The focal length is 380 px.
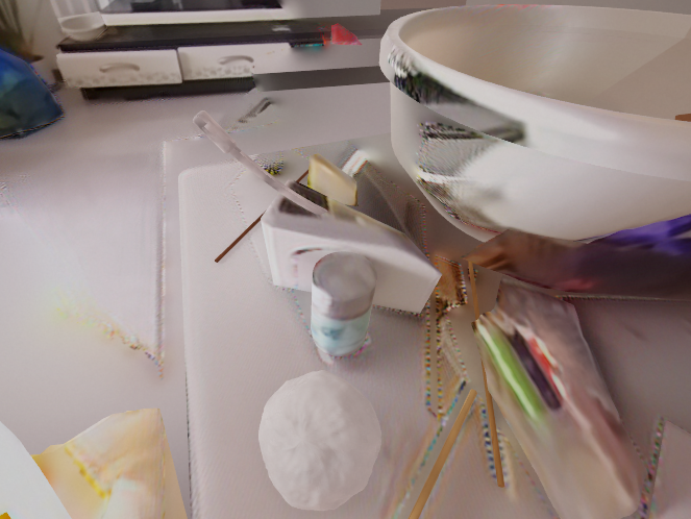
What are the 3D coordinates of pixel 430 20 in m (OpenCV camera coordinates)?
(0.093, -0.261, 0.387)

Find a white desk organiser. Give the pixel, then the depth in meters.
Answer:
(292, 247), 0.318 meters

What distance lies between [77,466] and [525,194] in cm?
45.0

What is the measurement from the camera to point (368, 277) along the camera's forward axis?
275 millimetres

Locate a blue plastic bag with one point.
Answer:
(4, 99)

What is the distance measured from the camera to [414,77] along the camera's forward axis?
0.842 feet

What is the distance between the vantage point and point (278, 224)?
307mm

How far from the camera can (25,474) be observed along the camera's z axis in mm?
270

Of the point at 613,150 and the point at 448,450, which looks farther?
the point at 448,450

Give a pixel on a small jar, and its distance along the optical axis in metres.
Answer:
(348, 329), 0.287 metres

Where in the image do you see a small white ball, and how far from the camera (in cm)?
(329, 467), 20.7 cm

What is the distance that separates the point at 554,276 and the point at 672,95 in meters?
0.315

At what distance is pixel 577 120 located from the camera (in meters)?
0.197

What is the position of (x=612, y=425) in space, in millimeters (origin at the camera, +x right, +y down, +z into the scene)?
(174, 105, 282)

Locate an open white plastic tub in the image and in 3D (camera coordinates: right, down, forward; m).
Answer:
[566, 124], at (0.116, -0.073, 0.200)

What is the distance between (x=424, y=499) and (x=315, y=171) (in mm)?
285

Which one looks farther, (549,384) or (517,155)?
(549,384)

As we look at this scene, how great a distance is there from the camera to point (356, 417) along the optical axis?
22.0 cm

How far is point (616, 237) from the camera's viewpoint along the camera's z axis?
12.29 inches

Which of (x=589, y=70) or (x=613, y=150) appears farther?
(x=589, y=70)

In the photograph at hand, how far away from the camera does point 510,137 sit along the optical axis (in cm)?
22.0

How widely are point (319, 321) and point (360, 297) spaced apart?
45 millimetres
